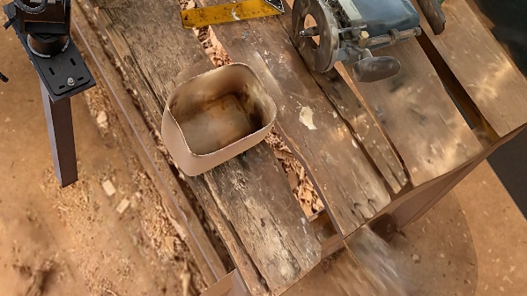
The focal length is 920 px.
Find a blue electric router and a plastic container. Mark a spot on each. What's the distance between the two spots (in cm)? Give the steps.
Blue electric router: at (371, 15), depth ≈ 170.0 cm
Plastic container: at (232, 95), depth ≈ 168.0 cm
Difference across the image ≈ 29.5 cm
Depth difference = 170.0 − 168.0 = 2.0 cm
Straight-line distance = √(difference across the image² + depth difference²) = √(29.5² + 2.0²) = 29.6 cm
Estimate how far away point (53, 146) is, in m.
2.08
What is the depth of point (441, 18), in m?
1.79
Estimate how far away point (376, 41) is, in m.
1.69
